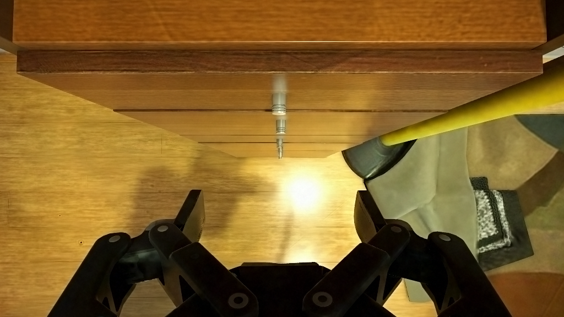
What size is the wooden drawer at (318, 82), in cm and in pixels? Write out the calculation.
Real span ≈ 34.8 cm
Opposite edges: (40, 82), (519, 82)
Apparent span = 519 - 40 = 479 px
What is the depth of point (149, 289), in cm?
128.7
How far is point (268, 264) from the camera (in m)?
0.127
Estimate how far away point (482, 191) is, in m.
1.287
